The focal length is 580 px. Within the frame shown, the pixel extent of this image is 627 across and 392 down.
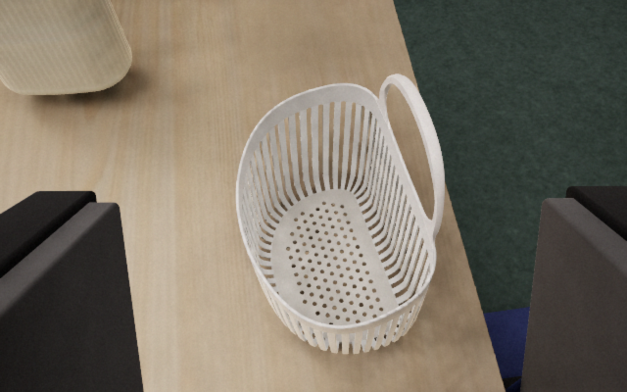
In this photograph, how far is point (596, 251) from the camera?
0.164 feet

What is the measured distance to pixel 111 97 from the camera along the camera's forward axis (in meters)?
0.458

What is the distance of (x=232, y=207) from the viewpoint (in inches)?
16.04

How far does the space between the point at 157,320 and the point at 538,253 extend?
33.6cm

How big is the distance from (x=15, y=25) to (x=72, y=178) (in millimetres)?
110

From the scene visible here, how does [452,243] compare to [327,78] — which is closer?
[452,243]

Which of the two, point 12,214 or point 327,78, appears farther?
point 327,78

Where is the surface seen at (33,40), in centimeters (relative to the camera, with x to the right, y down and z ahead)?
(-18.1, -10.1, 37.8)

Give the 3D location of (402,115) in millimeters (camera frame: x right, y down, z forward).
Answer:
(67, -61, 443)

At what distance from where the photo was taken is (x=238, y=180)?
0.304m

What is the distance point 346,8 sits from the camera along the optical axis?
1.642ft

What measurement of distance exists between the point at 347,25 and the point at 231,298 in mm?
252

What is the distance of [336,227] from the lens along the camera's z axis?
1.294 ft

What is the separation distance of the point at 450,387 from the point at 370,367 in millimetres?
48

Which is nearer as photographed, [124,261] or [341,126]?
[124,261]

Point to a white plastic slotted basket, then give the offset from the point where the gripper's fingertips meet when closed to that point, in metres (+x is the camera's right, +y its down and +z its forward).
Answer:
[284, 275], offset (-0.021, 0.039, 0.311)

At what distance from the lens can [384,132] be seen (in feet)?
1.084

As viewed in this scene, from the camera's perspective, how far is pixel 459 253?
386 mm
